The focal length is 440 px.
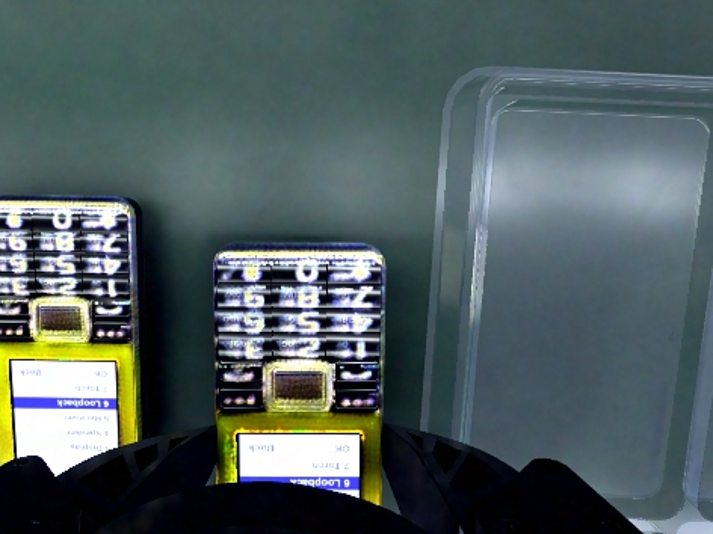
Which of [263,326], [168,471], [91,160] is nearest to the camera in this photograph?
[168,471]

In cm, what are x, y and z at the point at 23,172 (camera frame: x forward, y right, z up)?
(16.1, -13.0, 3.7)

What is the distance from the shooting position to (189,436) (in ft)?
0.438

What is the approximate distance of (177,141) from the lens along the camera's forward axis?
163mm

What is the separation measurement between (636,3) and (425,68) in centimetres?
8.2

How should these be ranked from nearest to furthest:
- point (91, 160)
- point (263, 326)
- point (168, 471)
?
point (168, 471) → point (263, 326) → point (91, 160)

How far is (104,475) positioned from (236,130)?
0.390 feet

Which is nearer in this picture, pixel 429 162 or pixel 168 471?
pixel 168 471

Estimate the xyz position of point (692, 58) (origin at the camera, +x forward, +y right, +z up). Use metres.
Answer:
(0.173, 0.127, 0.080)

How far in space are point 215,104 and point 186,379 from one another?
0.111m

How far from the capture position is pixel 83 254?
0.510 ft

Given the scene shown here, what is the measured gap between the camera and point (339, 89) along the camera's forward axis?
0.165 metres

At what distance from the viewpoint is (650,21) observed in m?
0.169

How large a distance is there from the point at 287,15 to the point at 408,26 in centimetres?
4.6

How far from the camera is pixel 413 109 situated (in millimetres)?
168

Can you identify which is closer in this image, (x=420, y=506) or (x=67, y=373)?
(x=420, y=506)

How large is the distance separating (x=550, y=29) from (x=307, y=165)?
10.5 cm

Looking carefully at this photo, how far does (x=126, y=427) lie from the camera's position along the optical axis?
0.169 m

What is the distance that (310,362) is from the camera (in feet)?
0.472

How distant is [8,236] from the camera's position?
152mm

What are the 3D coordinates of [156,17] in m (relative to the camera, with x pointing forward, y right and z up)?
(0.154, -0.075, 0.094)

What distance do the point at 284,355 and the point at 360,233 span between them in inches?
2.30
